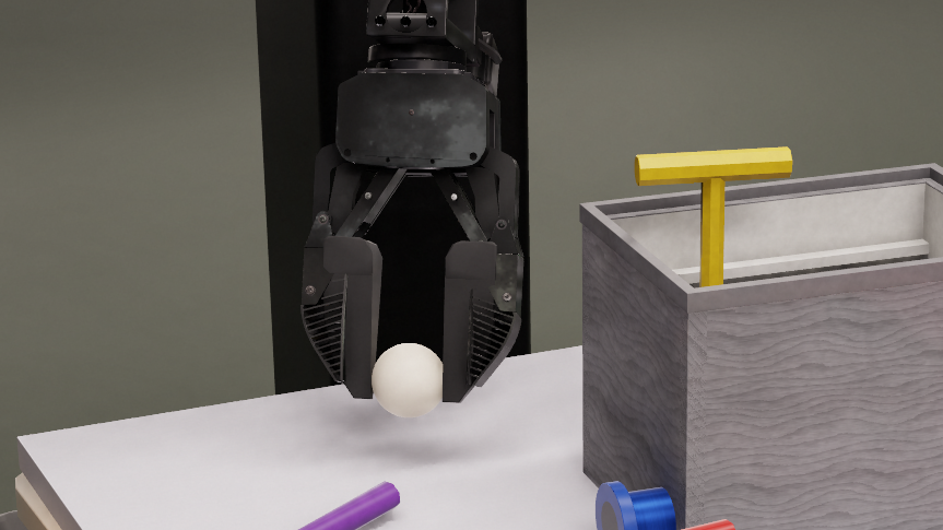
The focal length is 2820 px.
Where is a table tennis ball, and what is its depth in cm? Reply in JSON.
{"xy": [414, 374], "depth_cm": 148.1}
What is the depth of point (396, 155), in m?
1.47
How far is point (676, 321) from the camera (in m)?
1.33
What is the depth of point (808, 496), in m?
1.38
